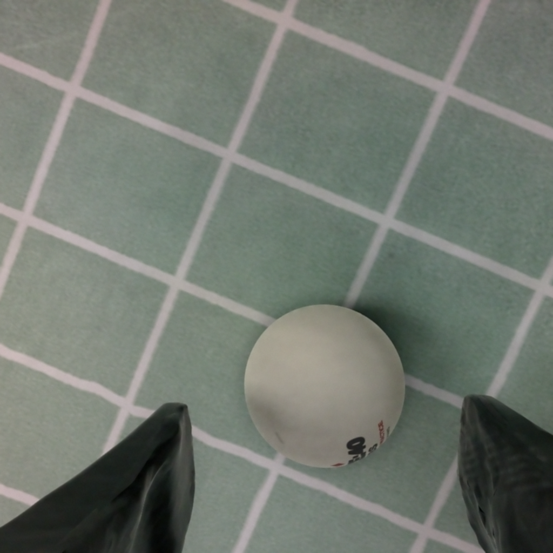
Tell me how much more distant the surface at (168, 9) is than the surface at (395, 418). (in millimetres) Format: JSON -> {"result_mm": 23}
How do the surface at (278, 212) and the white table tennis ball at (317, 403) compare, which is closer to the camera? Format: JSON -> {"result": "white table tennis ball at (317, 403)"}
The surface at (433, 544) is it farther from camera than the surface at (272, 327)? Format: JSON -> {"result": true}
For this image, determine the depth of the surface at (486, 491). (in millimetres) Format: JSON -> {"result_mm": 100}
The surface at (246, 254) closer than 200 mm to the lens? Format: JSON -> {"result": true}
